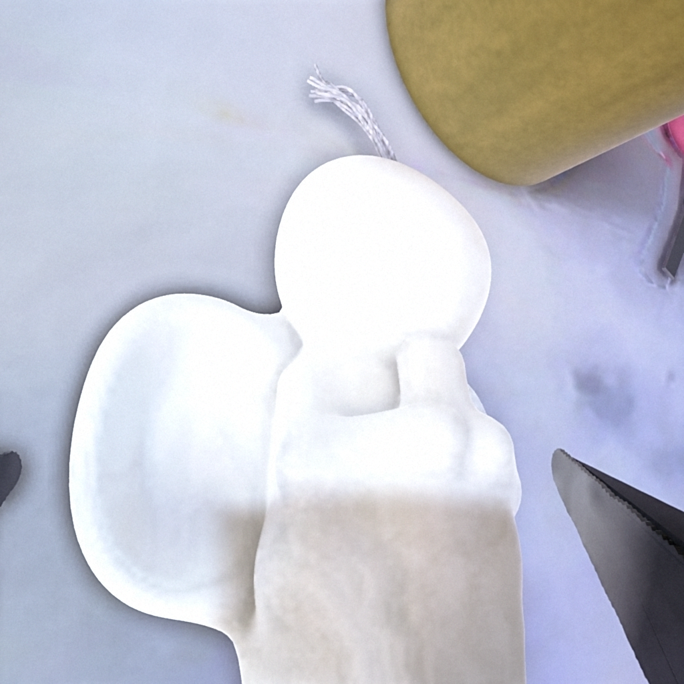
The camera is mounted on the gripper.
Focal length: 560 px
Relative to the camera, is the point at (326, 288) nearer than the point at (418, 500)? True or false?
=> false
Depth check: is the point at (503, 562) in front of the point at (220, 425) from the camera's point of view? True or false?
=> true
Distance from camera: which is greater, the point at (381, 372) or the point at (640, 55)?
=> the point at (640, 55)
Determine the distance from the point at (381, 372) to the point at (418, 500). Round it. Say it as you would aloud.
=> three centimetres
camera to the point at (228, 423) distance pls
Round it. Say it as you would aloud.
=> eleven centimetres
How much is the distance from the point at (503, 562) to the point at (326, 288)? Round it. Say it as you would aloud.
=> five centimetres
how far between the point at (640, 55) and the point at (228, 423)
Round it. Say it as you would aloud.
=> twelve centimetres
